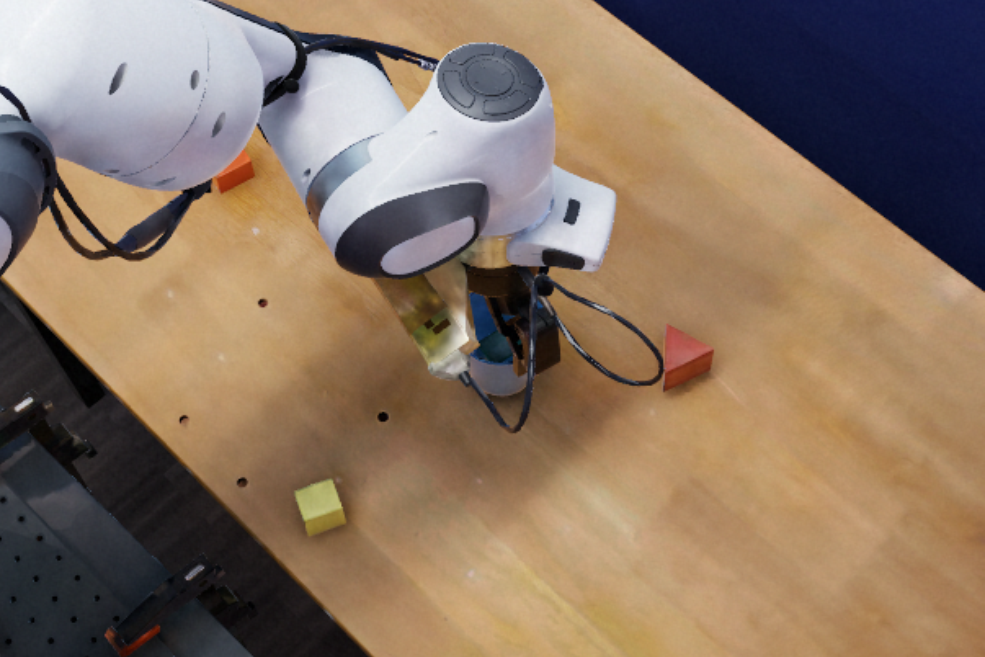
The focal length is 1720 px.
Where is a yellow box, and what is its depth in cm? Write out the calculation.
Position in the image: (324, 512)
Edge pixels: (312, 484), (328, 529)
Apparent size = √((328 − 312)² + (529 − 484)²) = 48 px
Actual size ≈ 4.1 cm
Distance from the camera = focal length × actual size / apparent size = 1720 × 4.1 / 48 = 146.9 cm
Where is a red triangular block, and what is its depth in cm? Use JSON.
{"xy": [681, 355], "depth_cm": 144.8}
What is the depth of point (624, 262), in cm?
154.1
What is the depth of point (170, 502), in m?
2.269
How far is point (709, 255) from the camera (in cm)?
153.6
